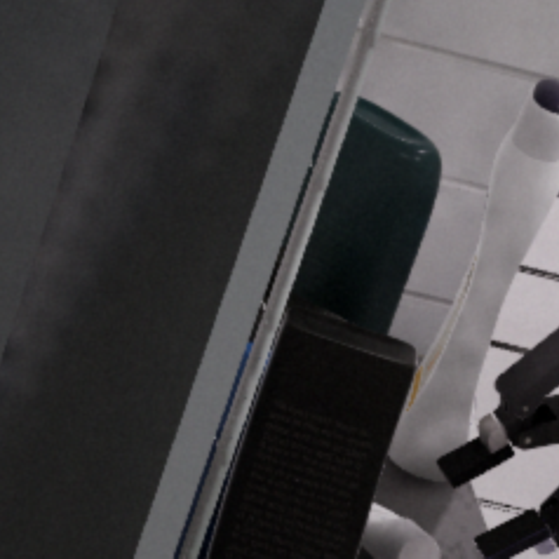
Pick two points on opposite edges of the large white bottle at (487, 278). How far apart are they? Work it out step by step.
Physical size ≈ 19.2 cm
Edges: (418, 476), (531, 157)
Size in pixels = √((531 − 418)² + (476 − 157)²) = 338 px
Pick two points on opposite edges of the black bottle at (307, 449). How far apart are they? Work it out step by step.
Physical size ≈ 7.0 cm
Edges: (244, 429), (382, 473)
Size in pixels = √((382 − 244)² + (473 − 429)²) = 145 px
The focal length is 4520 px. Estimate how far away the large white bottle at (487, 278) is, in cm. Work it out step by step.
Distance = focal length × physical size / size in pixels = 4520 × 19.2 / 338 = 256.8 cm
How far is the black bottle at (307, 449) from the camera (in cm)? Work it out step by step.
Distance = focal length × physical size / size in pixels = 4520 × 7.0 / 145 = 218.2 cm
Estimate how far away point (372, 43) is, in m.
2.087
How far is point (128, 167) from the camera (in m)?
2.401
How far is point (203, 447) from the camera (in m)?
2.126
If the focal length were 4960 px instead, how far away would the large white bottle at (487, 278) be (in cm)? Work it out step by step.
Distance = focal length × physical size / size in pixels = 4960 × 19.2 / 338 = 281.8 cm
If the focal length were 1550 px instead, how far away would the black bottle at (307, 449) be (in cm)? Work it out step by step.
Distance = focal length × physical size / size in pixels = 1550 × 7.0 / 145 = 74.8 cm
